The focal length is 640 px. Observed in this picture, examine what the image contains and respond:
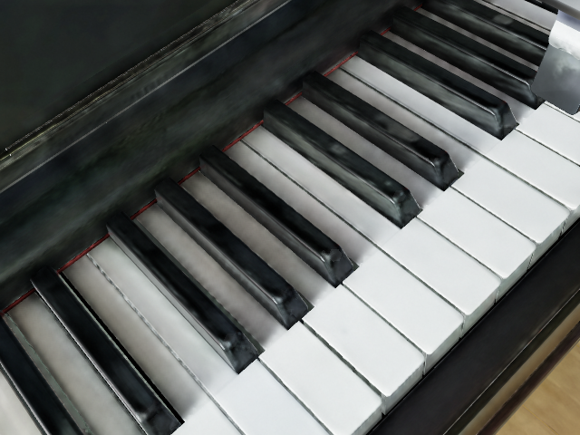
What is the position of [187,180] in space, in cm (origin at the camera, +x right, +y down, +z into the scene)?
(-5.1, -1.8, 31.9)

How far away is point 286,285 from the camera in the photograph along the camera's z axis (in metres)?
0.262

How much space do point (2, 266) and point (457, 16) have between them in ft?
0.879

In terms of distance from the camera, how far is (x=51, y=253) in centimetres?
28.3

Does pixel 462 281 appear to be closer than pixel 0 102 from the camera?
No

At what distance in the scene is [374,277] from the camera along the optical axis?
0.896 ft

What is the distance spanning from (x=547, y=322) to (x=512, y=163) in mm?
74

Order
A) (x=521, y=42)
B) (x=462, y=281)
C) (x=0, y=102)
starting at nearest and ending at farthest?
(x=0, y=102), (x=462, y=281), (x=521, y=42)

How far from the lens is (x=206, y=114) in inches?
12.11

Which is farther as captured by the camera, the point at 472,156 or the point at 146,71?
the point at 472,156

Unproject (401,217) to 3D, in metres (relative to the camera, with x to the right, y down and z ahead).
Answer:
(0.049, 0.000, 0.285)

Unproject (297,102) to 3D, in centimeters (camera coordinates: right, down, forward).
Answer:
(0.4, -6.1, 34.1)

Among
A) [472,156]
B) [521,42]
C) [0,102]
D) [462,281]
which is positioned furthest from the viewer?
[521,42]

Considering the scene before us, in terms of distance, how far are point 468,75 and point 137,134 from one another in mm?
173

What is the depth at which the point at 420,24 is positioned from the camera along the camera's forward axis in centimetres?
34.9

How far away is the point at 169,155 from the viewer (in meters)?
0.304

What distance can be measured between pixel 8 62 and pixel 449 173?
191mm

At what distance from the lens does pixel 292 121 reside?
0.318 m

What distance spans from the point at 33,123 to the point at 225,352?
11.5 cm

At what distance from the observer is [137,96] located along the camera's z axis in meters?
0.275

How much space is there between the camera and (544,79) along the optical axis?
0.843 ft

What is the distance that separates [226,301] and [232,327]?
0.023m

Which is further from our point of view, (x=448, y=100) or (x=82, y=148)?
(x=448, y=100)
